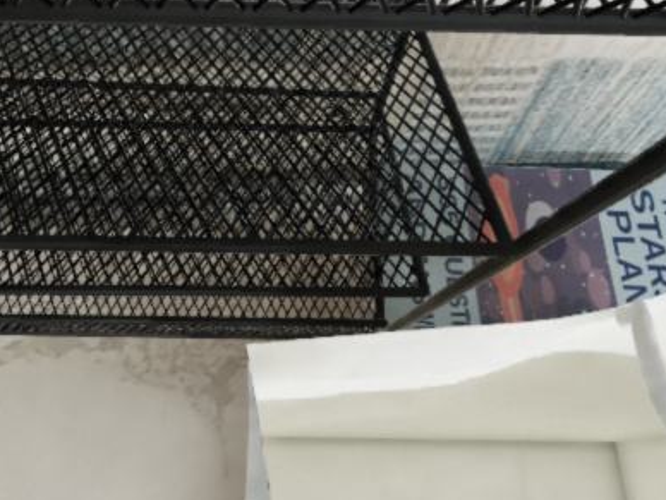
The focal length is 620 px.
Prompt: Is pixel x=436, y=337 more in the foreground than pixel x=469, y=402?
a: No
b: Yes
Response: b

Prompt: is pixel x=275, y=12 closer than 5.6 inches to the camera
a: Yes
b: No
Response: a

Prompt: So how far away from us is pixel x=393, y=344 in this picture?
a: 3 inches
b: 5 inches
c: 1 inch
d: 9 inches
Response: b

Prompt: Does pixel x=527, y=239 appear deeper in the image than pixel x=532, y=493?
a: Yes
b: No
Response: b

